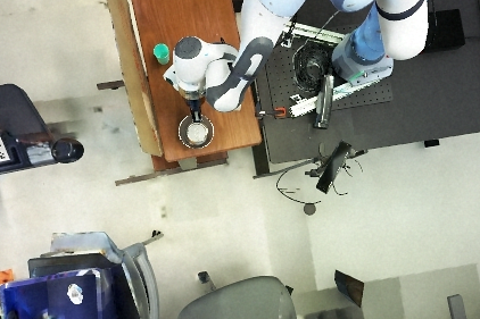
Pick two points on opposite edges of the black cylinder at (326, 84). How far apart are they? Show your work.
Actual size: about 26.4 cm
Edges: (320, 129), (330, 57)
Apparent size = sqrt((330 - 320)^2 + (129 - 57)^2) = 73 px
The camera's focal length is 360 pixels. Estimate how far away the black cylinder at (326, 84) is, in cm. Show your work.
Distance from the camera = focal length * actual size / apparent size = 360 * 26.4 / 73 = 130.2 cm
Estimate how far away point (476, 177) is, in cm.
225.1
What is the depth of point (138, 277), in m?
1.250
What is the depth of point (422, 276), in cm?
219.6
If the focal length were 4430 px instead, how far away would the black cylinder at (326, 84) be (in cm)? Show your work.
Distance from the camera = focal length * actual size / apparent size = 4430 * 26.4 / 73 = 1602.1 cm
